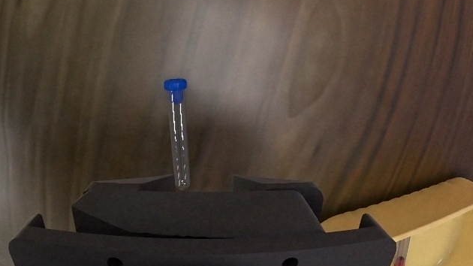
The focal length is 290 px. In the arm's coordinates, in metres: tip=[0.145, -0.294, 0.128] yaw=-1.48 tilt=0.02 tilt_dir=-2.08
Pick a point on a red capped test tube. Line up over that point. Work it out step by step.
Red capped test tube: pixel (401, 249)
Where the gripper would land: (201, 155)
Error right in the image ≈ 0.208 m
Error up in the image ≈ -0.107 m
Image right, in the arm's axes = (cos(yaw), sin(yaw)) = (cos(-1.48), sin(-1.48)) = (0.091, -0.996)
Image up, in the arm's axes = (-sin(yaw), cos(yaw)) = (0.996, 0.091)
Move = error right · image right + error up · image up = 0.208 · (0.091, -0.996) + (-0.107) · (0.996, 0.091) = (-0.088, -0.217) m
Target = tip + move = (0.145, -0.294) + (-0.088, -0.217) = (0.057, -0.511) m
Distance to move = √((-0.088)² + (-0.217)²) = 0.234 m
Lined up to begin with (within 0.02 m)? 0.234 ≥ 0.02, so no
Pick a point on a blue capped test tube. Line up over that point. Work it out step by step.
Blue capped test tube: pixel (182, 184)
Where the gripper would land: (201, 155)
Error right in the image ≈ -0.014 m
Error up in the image ≈ -0.018 m
Image right, in the arm's axes = (cos(yaw), sin(yaw)) = (cos(-1.48), sin(-1.48)) = (0.091, -0.996)
Image up, in the arm's axes = (-sin(yaw), cos(yaw)) = (0.996, 0.091)
Move = error right · image right + error up · image up = -0.014 · (0.091, -0.996) + (-0.018) · (0.996, 0.091) = (-0.019, 0.012) m
Target = tip + move = (0.145, -0.294) + (-0.019, 0.012) = (0.126, -0.282) m
Distance to move = √((-0.019)² + 0.012²) = 0.022 m
Lined up to begin with (within 0.02 m)? 0.022 ≥ 0.02, so no
